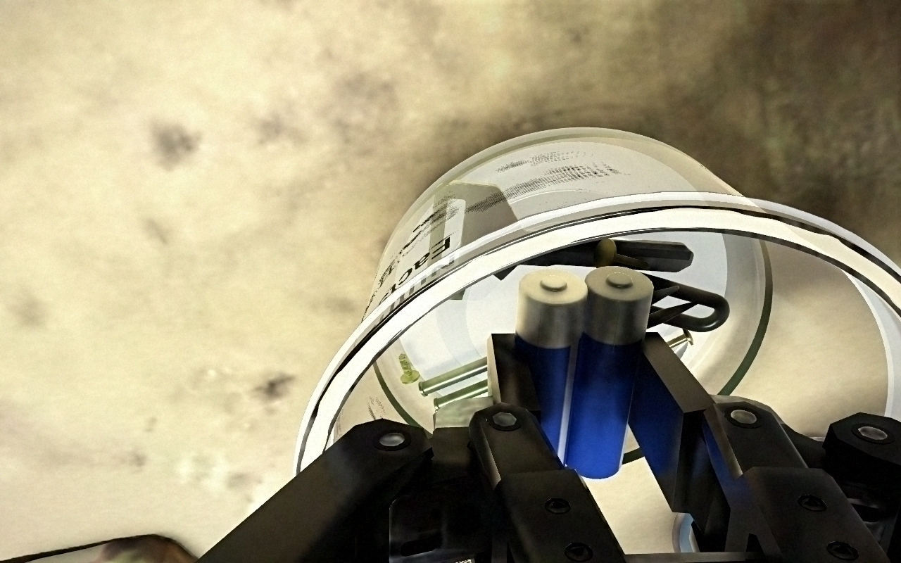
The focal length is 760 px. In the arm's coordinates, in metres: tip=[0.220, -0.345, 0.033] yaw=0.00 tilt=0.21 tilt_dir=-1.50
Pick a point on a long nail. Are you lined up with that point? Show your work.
Long nail: pixel (450, 378)
Going straight down, the gripper lands at: (554, 317)
Error right in the picture ≈ -0.026 m
Error up in the picture ≈ -0.017 m
Picture right, in the arm's axes = (cos(yaw), sin(yaw)) = (cos(0.00), sin(0.00)) = (1.000, 0.000)
Picture up, in the arm's axes = (-sin(yaw), cos(yaw)) = (0.000, 1.000)
Move = error right · picture right + error up · picture up = -0.026 · (1.000, 0.000) + (-0.017) · (0.000, 1.000) = (-0.026, -0.017) m
New position = tip + move = (0.220, -0.345) + (-0.026, -0.017) = (0.194, -0.362) m
Length of the move = √((-0.026)² + (-0.017)²) = 0.031 m
Lined up (within 0.02 m)? 0.031 ≥ 0.02, so no
